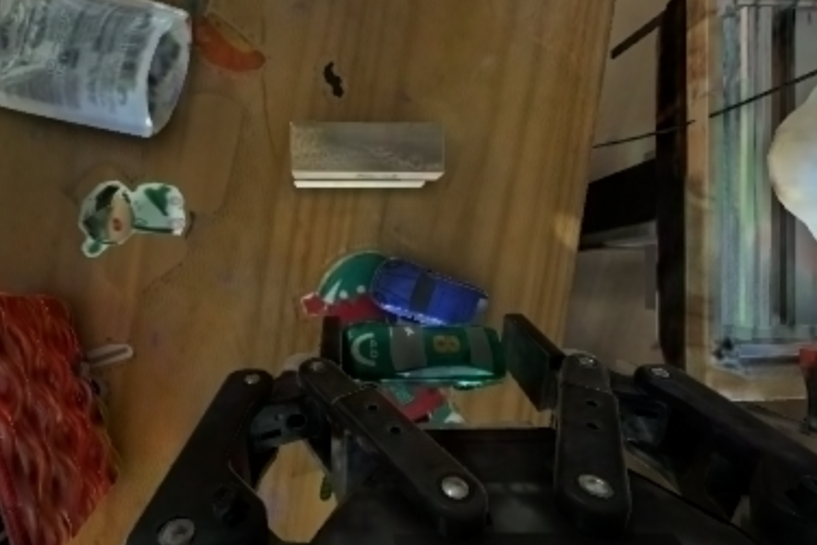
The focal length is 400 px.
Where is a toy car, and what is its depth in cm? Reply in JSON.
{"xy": [482, 360], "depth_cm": 15.9}
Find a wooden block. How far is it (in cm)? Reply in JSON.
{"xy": [415, 138], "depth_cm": 19.8}
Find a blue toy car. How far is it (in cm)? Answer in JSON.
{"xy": [393, 282], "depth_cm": 22.5}
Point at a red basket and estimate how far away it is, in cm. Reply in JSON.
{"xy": [7, 406], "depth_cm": 16.7}
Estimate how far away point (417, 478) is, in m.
0.07
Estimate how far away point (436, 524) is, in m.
0.07
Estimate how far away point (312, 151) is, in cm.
19.6
